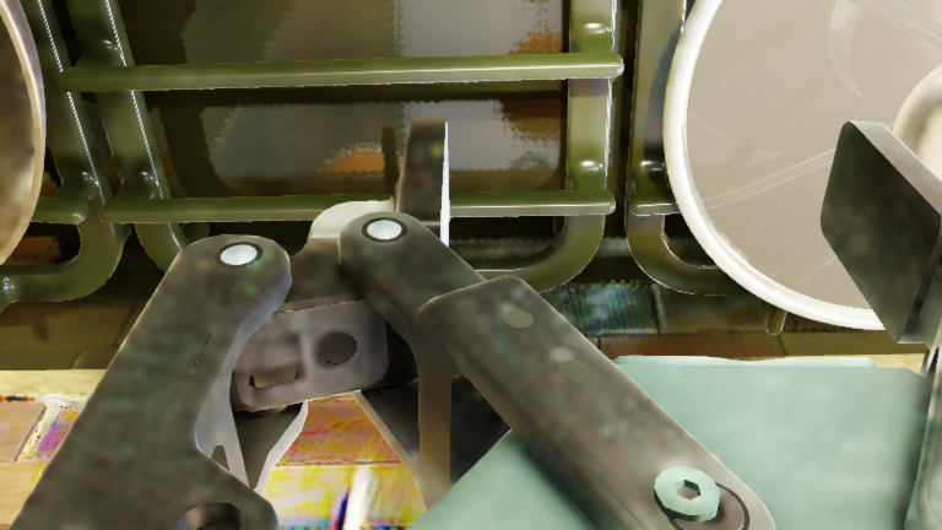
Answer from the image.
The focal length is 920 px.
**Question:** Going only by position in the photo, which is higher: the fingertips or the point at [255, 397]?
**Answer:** the fingertips

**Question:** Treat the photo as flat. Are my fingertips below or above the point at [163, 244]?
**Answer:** above

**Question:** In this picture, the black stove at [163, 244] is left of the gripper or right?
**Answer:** left

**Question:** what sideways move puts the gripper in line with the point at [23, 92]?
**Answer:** 184 mm left

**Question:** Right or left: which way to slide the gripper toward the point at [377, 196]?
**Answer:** left

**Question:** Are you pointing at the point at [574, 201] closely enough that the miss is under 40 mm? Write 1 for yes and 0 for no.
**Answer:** 0

